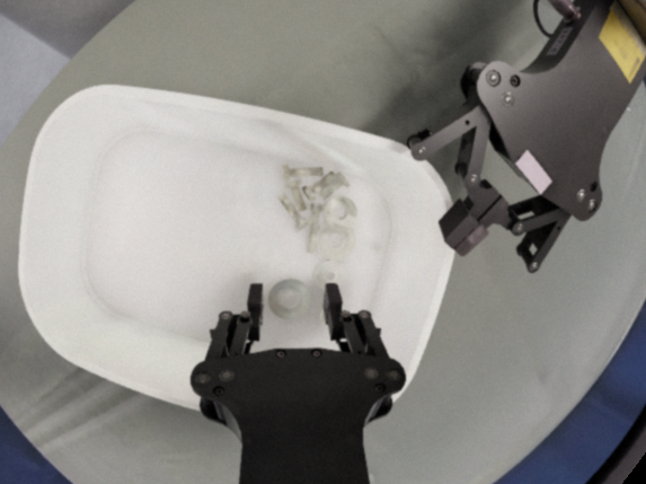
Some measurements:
Between the surface at <363, 280> and the surface at <112, 315>, the end effector is closest to the surface at <363, 280>.
Moving straight along its axis, the tool tip reaches the level of the small washer seen at <335, 256> after 2.7 centimeters.
To face the small washer seen at <335, 256> head-on, the hand should translate 2.8 centimeters right and 1.2 centimeters up.
For alignment with the surface at <316, 262>, the direction of travel is right.
The approach depth from the fingertips to the surface at <316, 262> is about 2.9 centimeters.
